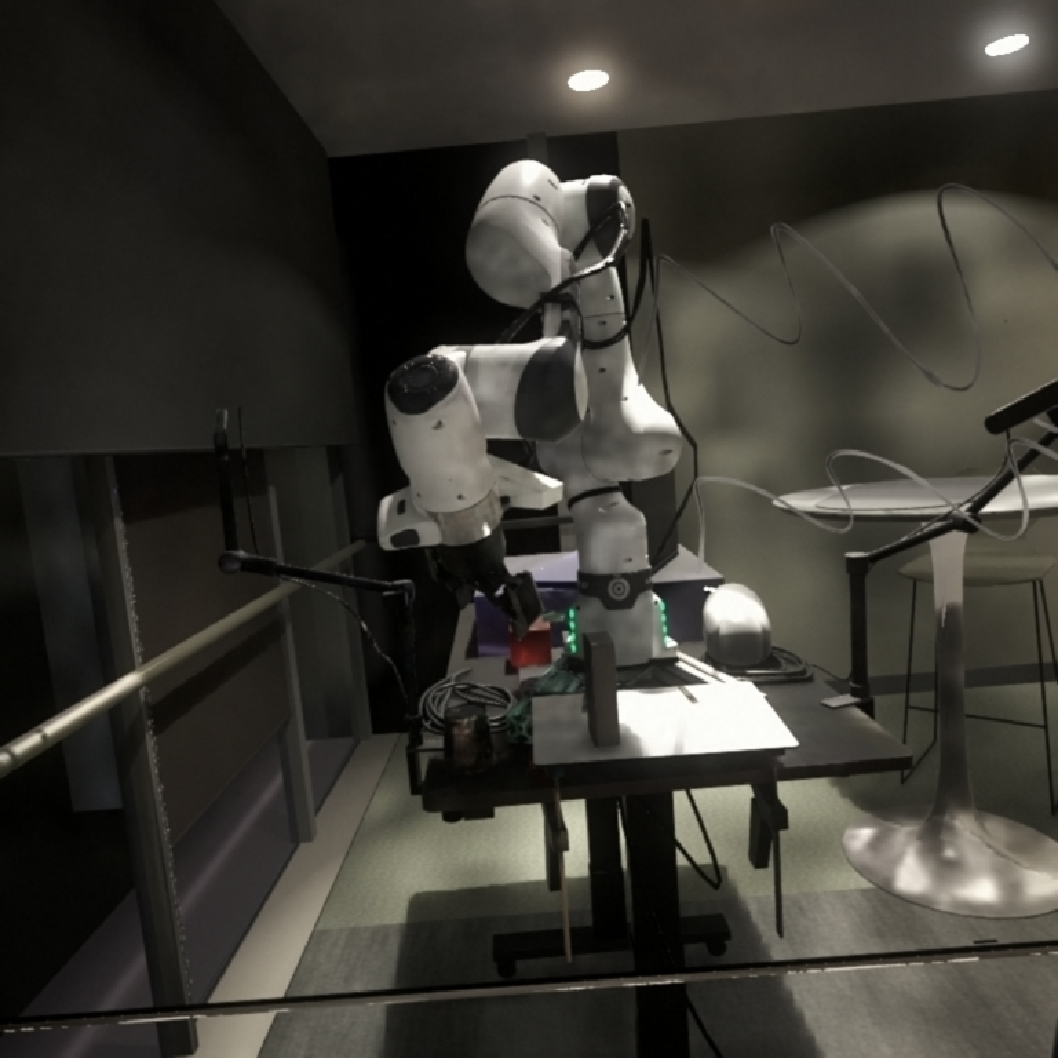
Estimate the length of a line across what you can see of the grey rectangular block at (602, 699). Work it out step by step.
True size ≈ 13.1 cm
Edge pixels: (598, 632), (605, 746)
Size in the image = √((605 − 598)² + (746 − 632)²) = 114 px
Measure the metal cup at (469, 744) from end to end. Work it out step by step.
True size ≈ 9.2 cm
Edge pixels: (469, 702), (469, 773)
Size in the image = 773 − 702 = 71 px
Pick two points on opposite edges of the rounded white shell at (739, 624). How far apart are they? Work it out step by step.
True size ≈ 11.1 cm
Edge pixels: (702, 624), (770, 624)
Size in the image = 770 − 702 = 68 px
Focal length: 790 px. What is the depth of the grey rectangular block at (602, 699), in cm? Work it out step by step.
Distance from the camera = focal length × true size ÷ size in the image = 790 × 13.1 ÷ 114 = 90.8 cm
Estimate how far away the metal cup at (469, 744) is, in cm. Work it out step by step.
Distance from the camera = focal length × true size ÷ size in the image = 790 × 9.2 ÷ 71 = 102.4 cm
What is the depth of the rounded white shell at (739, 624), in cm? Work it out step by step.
Distance from the camera = focal length × true size ÷ size in the image = 790 × 11.1 ÷ 68 = 129.0 cm
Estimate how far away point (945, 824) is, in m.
2.244
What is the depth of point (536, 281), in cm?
87.9
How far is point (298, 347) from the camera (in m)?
2.675
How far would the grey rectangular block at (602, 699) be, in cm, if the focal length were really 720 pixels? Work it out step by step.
Distance from the camera = focal length × true size ÷ size in the image = 720 × 13.1 ÷ 114 = 82.7 cm
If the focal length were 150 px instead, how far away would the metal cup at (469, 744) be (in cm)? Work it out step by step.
Distance from the camera = focal length × true size ÷ size in the image = 150 × 9.2 ÷ 71 = 19.4 cm
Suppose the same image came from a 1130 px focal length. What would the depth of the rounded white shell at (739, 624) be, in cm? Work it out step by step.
Distance from the camera = focal length × true size ÷ size in the image = 1130 × 11.1 ÷ 68 = 184.5 cm
